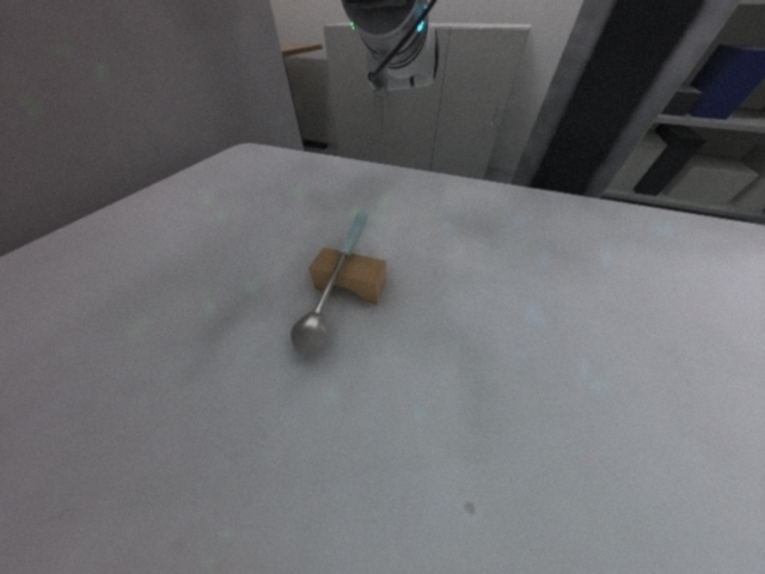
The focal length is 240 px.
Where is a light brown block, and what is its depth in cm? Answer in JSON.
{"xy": [373, 282], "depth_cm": 19.2}
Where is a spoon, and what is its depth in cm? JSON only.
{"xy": [308, 333], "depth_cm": 16.6}
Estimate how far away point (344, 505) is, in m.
0.13
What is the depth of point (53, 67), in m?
0.26
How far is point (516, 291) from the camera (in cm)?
22.2
